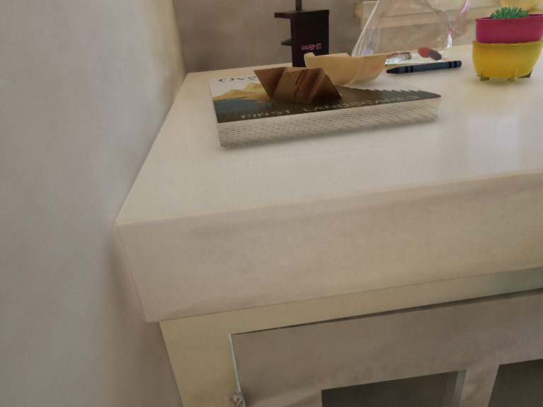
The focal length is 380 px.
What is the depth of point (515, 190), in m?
0.192
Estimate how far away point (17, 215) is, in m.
0.105
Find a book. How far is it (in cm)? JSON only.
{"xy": [241, 106], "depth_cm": 28.2}
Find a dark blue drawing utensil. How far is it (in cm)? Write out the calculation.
Position in the image: (445, 66)
Edge pixels: (386, 71), (461, 63)
Size in pixels = sqrt((461 - 386)**2 + (71 - 63)**2) = 75 px
Physical size ~ 8.7 cm
Depth = focal length * physical size / size in pixels = 380 * 8.7 / 75 = 44.1 cm
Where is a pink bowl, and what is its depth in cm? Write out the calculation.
Position in the image: (505, 34)
Edge pixels: (508, 18), (510, 43)
Size in pixels = sqrt((510 - 508)**2 + (43 - 18)**2) = 25 px
Physical size ~ 2.0 cm
Depth = focal length * physical size / size in pixels = 380 * 2.0 / 25 = 30.4 cm
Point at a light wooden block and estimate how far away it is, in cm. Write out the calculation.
Position in the image: (359, 71)
Edge pixels: (345, 53), (345, 85)
Size in pixels = 85 - 53 = 32 px
Physical size ~ 2.7 cm
Depth = focal length * physical size / size in pixels = 380 * 2.7 / 32 = 32.1 cm
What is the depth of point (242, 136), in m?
0.251
